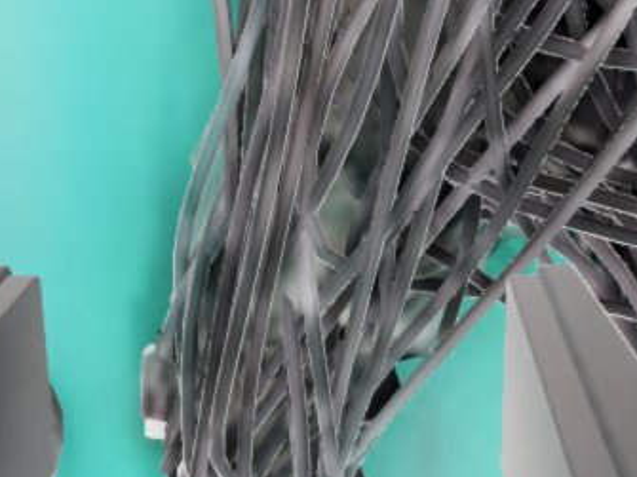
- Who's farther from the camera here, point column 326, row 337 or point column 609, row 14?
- Point column 326, row 337
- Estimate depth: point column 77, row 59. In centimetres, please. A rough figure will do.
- 24 centimetres
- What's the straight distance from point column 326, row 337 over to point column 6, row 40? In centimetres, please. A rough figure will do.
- 10 centimetres
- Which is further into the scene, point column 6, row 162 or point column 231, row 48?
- Point column 6, row 162
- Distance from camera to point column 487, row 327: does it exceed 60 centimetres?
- No
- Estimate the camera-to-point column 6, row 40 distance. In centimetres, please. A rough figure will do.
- 24 centimetres
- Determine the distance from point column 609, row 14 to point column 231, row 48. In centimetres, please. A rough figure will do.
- 7 centimetres
